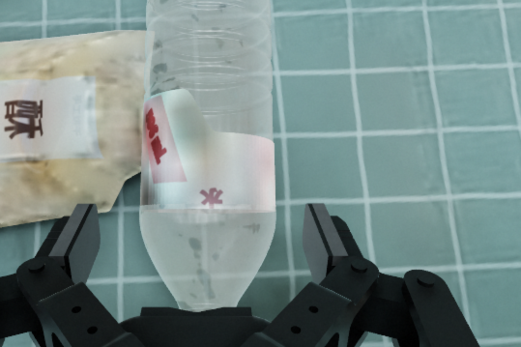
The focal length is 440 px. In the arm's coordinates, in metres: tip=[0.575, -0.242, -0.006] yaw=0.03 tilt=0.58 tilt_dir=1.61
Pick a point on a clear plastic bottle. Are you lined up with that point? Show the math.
Clear plastic bottle: at (209, 144)
Where the gripper would land: (204, 217)
Gap right in the picture ≈ 0.003 m
Gap up in the picture ≈ 0.029 m
Picture right, in the arm's axes = (cos(yaw), sin(yaw)) = (cos(0.03), sin(0.03)) = (1.000, 0.030)
Picture up, in the arm's axes = (-sin(yaw), cos(yaw)) = (-0.030, 1.000)
Move = gap right × picture right + gap up × picture up = 0.003 × (1.000, 0.030) + 0.029 × (-0.030, 1.000) = (0.002, 0.029) m
New position = tip + move = (0.575, -0.242) + (0.002, 0.029) = (0.577, -0.213) m
Length of the move = √(0.002² + 0.029²) = 0.029 m
Lined up (within 0.02 m)? 0.029 ≥ 0.02, so no
